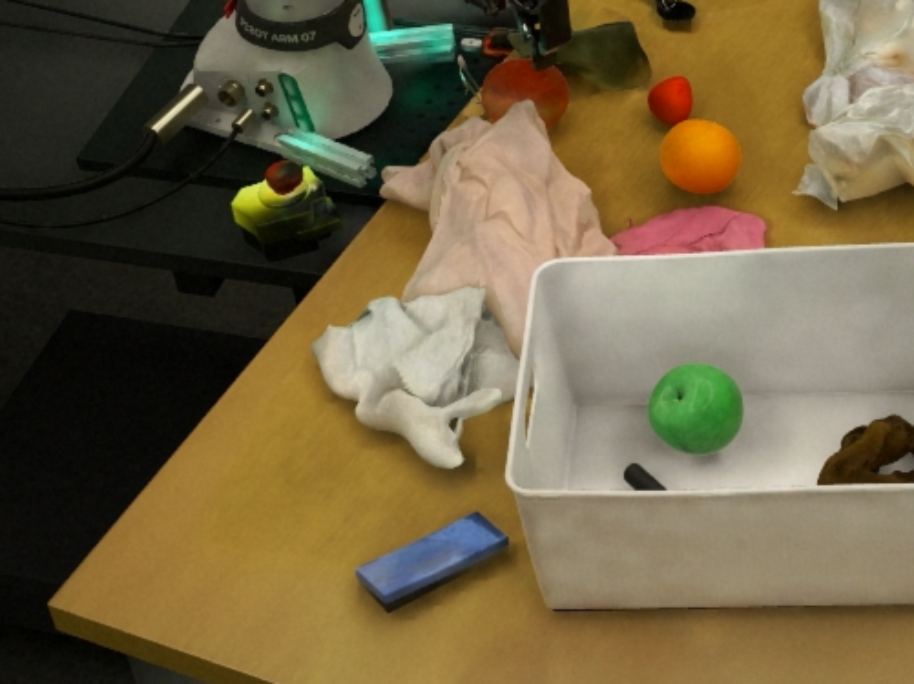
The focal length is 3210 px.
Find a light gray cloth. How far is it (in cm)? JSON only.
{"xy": [415, 380], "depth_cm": 279.4}
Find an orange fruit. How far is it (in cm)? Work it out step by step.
Location: (710, 148)
Edge pixels: (660, 156), (740, 156)
Apparent size = 740 - 660 = 80 px
True size: about 7.4 cm
Distance from the camera = focal length * true size / apparent size = 3210 * 7.4 / 80 = 296.9 cm
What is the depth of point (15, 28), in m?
3.512
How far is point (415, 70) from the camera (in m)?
3.323
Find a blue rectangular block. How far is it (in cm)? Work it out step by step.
Location: (393, 586)
Edge pixels: (368, 592), (497, 528)
Apparent size = sqrt((497 - 368)^2 + (592 - 528)^2) = 144 px
True size: about 12.1 cm
Distance from the camera = focal length * true size / apparent size = 3210 * 12.1 / 144 = 269.7 cm
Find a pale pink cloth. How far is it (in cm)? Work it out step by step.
Location: (502, 232)
Edge pixels: (401, 295), (583, 182)
Apparent size = sqrt((583 - 401)^2 + (295 - 182)^2) = 214 px
True size: about 20.0 cm
Distance from the camera = focal length * true size / apparent size = 3210 * 20.0 / 214 = 300.0 cm
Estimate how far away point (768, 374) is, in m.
2.761
